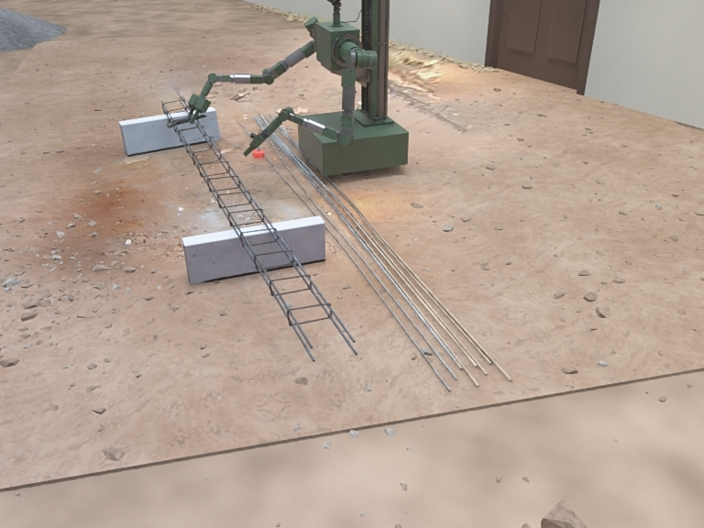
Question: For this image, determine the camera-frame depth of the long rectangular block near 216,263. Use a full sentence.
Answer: The image puts the long rectangular block near 216,263 at a depth of 2.82m.

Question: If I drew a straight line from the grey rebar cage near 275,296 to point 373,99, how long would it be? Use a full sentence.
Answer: The real-world distance between the grey rebar cage near 275,296 and point 373,99 is approximately 1.80m.

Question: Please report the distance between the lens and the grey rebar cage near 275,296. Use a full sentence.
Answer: The grey rebar cage near 275,296 lies at roughly 2.37m from the camera.

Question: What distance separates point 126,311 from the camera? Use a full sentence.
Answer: From where the picture was taken, point 126,311 is about 2.66m away.

